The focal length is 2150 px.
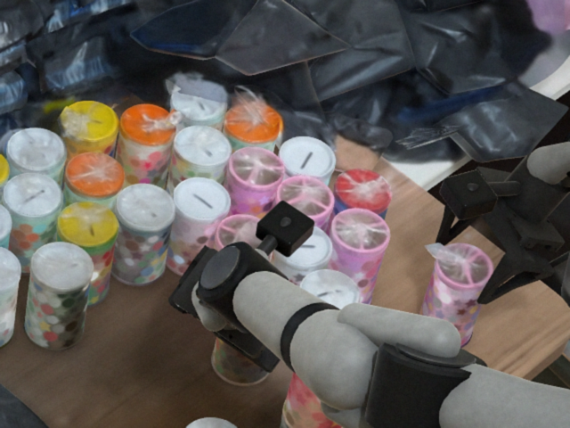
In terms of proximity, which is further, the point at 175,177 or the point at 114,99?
the point at 114,99

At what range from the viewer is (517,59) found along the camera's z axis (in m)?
2.455

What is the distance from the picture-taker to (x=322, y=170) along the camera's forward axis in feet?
7.457

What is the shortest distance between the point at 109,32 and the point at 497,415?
888 millimetres

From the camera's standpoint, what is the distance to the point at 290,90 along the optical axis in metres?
2.329

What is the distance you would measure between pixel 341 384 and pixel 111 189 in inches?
23.51

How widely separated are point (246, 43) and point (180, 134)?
126mm

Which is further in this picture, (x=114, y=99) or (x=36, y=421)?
(x=114, y=99)

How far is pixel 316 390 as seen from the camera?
1.690 metres

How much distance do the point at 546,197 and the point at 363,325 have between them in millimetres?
505

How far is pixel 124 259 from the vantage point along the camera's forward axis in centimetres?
222.4

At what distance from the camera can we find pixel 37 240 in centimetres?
219.5

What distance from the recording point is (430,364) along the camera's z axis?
1.631m

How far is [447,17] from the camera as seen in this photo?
244.2cm

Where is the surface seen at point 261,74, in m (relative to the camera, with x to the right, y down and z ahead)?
(-0.025, -0.150, 2.309)

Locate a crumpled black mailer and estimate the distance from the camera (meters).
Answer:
(458, 52), 2.428 meters

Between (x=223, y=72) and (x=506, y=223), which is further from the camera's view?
(x=223, y=72)

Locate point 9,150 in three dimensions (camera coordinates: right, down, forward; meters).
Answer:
(-0.285, -0.066, 2.218)
